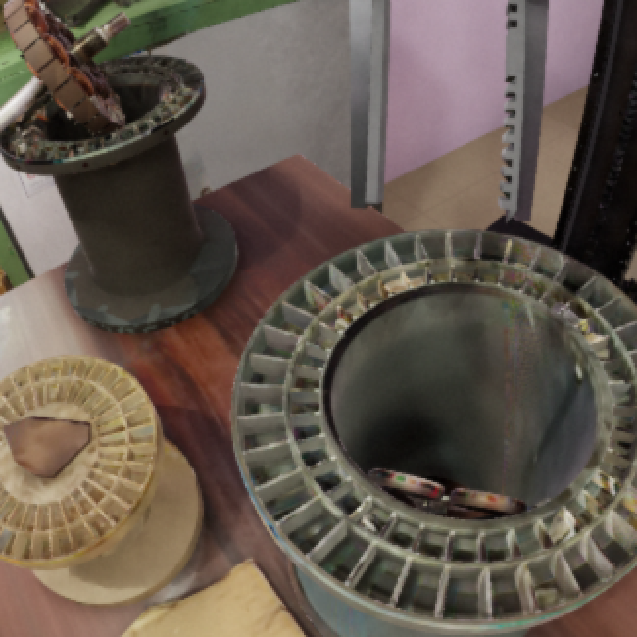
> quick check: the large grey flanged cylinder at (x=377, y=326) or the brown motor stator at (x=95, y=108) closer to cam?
The large grey flanged cylinder
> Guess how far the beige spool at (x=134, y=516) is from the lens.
Approx. 24.5 centimetres
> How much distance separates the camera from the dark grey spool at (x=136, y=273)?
Approx. 42.1 centimetres
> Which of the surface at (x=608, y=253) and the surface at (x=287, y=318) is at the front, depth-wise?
The surface at (x=287, y=318)
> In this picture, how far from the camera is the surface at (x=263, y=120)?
Approx. 96.7 centimetres
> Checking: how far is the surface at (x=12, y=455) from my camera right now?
Approx. 25.8 centimetres
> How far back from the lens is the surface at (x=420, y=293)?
Approx. 21.1 centimetres
